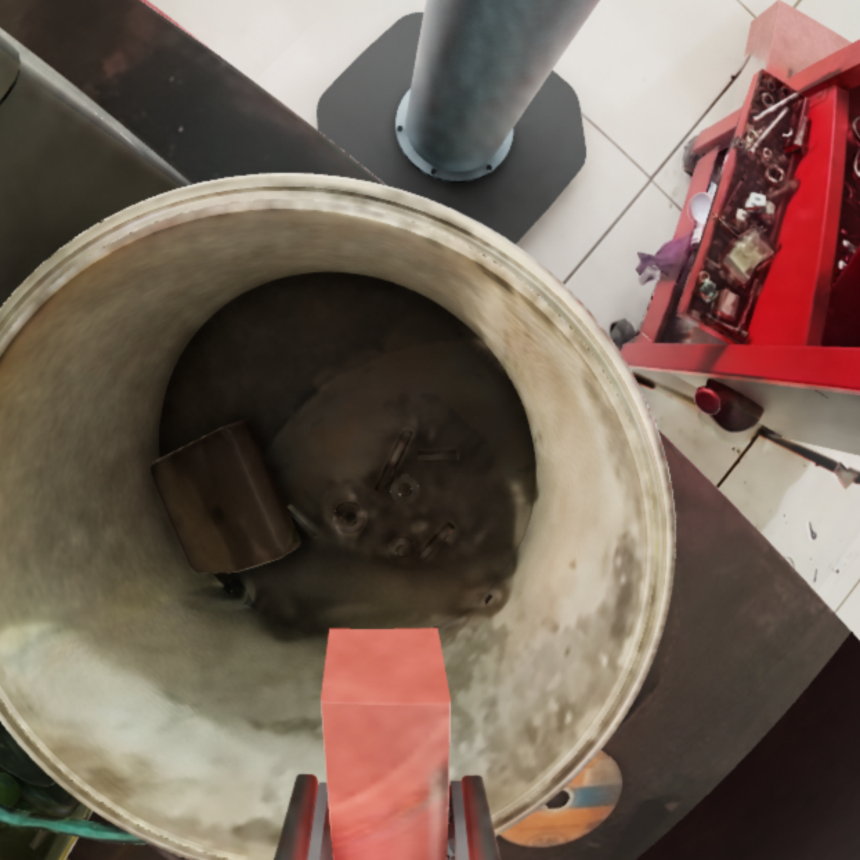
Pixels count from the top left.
1. Guess how far the bucket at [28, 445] is from the lens. Round it. Say it as you would aloud.
seventeen centimetres
2. For the hand to aim right at the bucket, up or down according to its camera?
up
3. is the bucket on the gripper's right side
True or false?
false
4. How much do the fingers need to go left or right to get in line with the small block? Round it. Say it as you would aloud.
left by six centimetres
5. Teleop check — nudging the hand 7 centimetres forward, would it still be short of the small block? True or false?
true
